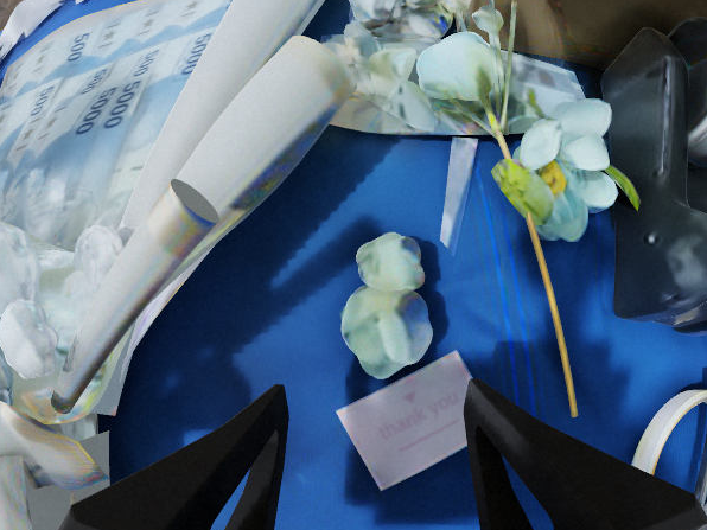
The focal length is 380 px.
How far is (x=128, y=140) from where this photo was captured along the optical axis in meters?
0.163

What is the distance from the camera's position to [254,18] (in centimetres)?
15.3

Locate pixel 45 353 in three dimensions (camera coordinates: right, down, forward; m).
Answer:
(-0.085, 0.023, 0.078)

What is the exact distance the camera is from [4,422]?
77 mm

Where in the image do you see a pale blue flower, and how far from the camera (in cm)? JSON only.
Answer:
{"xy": [546, 157], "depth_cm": 14.0}

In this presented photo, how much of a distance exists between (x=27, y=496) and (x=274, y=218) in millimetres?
159

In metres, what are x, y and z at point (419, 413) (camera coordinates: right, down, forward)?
(0.027, 0.061, 0.147)

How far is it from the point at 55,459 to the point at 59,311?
5.2cm

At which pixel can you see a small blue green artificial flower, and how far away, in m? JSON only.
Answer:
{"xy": [379, 339], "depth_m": 0.134}

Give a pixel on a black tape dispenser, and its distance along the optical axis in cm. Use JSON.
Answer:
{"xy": [690, 87], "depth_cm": 12.0}

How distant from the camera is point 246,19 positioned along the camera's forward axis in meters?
0.152

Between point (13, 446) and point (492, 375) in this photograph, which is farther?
point (492, 375)

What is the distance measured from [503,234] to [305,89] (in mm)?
109

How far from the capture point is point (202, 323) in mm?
163

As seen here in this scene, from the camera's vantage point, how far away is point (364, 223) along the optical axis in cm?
17.2

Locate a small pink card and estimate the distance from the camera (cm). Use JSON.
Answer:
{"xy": [411, 442], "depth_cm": 14.3}

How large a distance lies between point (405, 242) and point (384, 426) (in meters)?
0.075

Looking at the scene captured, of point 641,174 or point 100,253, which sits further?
point 641,174

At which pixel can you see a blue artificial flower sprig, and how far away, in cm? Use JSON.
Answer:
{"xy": [463, 51], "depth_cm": 14.4}

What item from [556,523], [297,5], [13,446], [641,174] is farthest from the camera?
[297,5]

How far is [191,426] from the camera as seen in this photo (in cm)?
15.0

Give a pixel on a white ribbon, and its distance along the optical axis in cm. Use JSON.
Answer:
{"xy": [53, 0], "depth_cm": 24.8}

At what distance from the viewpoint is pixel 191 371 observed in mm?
157
